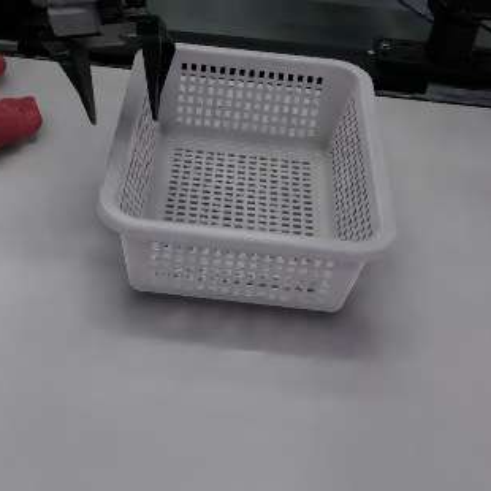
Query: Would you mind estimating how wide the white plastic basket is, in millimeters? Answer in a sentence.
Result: The physical width of the white plastic basket comes out to 268 millimetres.
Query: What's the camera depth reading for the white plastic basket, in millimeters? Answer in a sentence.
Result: The camera depth at the white plastic basket is 885 millimetres.
